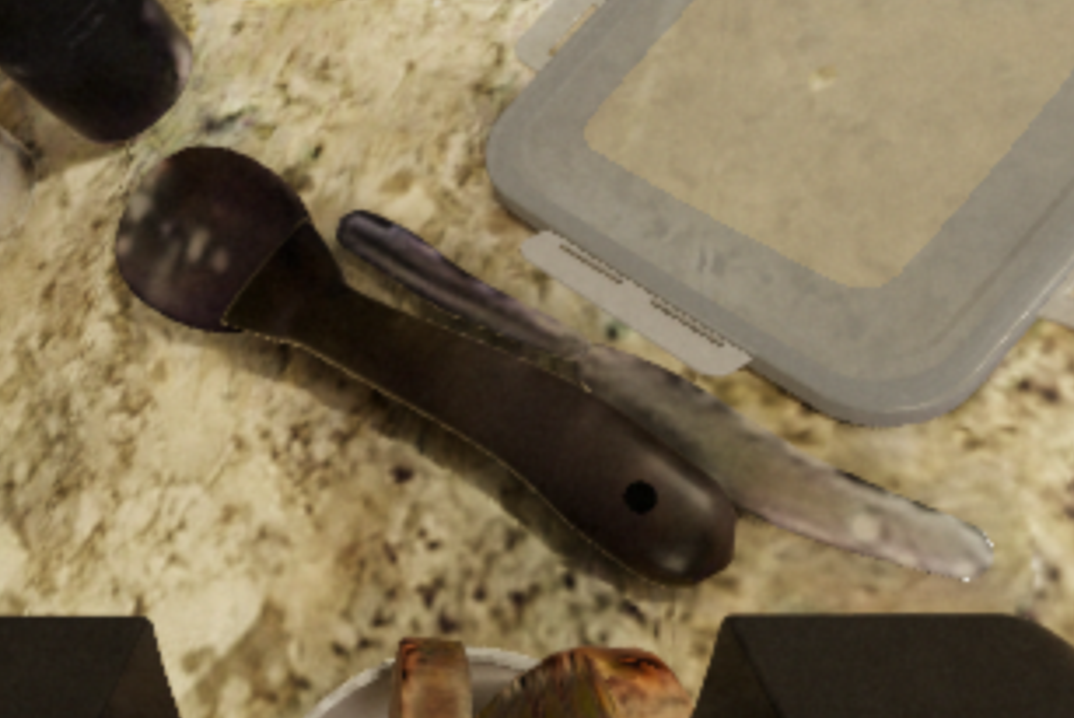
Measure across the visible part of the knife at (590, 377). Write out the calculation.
Actual size ≈ 21.0 cm
Edges: (342, 247), (975, 579)
Size in the image = √((975 − 342)² + (579 − 247)²) = 715 px
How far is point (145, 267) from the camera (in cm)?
34.1
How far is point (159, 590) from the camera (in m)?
0.288
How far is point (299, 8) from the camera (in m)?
0.402
